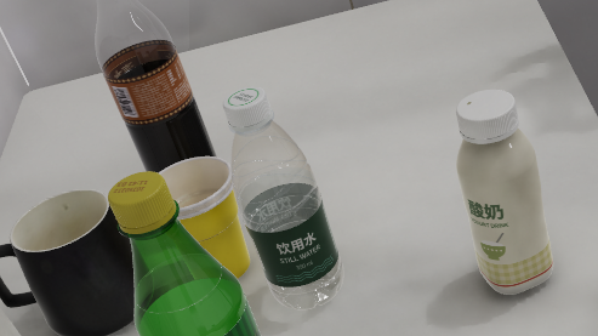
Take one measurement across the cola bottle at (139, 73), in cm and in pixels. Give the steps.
Actual size ≈ 6.2 cm
Edges: (107, 86), (179, 58)
Size in pixels = √((179 - 107)² + (86 - 58)²) = 77 px
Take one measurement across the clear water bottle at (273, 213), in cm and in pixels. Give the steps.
Actual size ≈ 5.9 cm
Edges: (245, 223), (321, 198)
Size in pixels = √((321 - 245)² + (223 - 198)²) = 80 px
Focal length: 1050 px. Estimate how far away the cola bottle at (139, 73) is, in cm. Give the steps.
Depth = focal length × actual size / size in pixels = 1050 × 6.2 / 77 = 84.5 cm
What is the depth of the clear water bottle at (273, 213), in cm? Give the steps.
Depth = focal length × actual size / size in pixels = 1050 × 5.9 / 80 = 77.4 cm
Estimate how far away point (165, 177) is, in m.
0.85
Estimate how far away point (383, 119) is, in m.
1.01
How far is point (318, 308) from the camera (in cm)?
81.3
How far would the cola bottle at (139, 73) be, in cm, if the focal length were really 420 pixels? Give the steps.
Depth = focal length × actual size / size in pixels = 420 × 6.2 / 77 = 33.8 cm
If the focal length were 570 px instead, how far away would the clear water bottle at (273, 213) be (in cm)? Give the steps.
Depth = focal length × actual size / size in pixels = 570 × 5.9 / 80 = 42.0 cm
